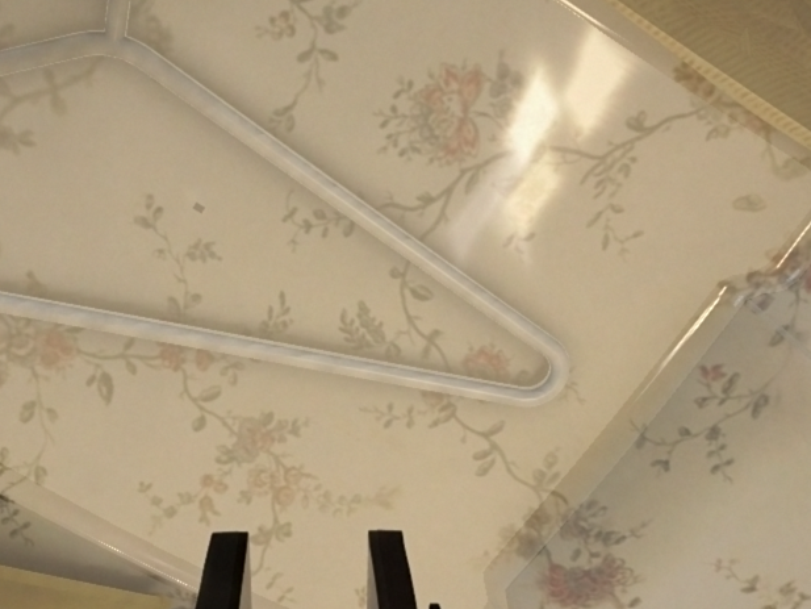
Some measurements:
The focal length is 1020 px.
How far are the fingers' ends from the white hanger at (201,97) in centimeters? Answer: 24.0 cm
